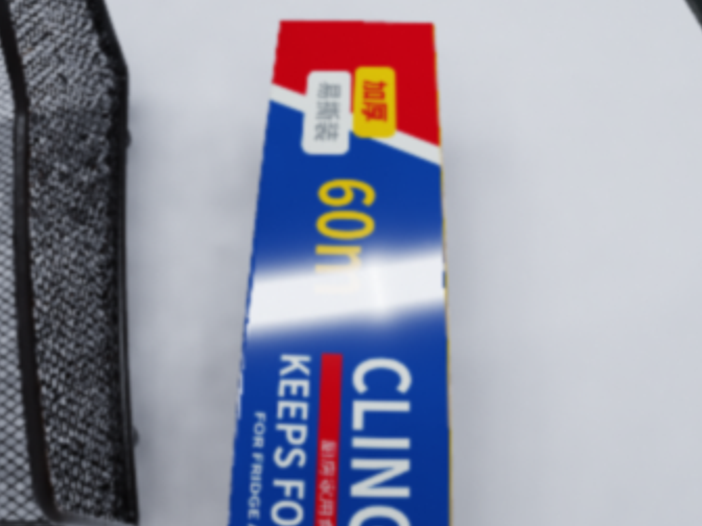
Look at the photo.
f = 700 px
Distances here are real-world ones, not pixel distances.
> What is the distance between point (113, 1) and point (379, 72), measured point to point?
0.157 metres
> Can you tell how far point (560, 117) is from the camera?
0.259 metres
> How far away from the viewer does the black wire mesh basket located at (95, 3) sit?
0.216 metres
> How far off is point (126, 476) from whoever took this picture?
0.188 metres
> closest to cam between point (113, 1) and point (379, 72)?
point (379, 72)
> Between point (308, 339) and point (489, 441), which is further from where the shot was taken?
point (489, 441)
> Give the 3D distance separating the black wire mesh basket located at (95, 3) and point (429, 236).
0.141 metres
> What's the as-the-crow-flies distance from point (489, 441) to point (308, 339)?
0.077 metres
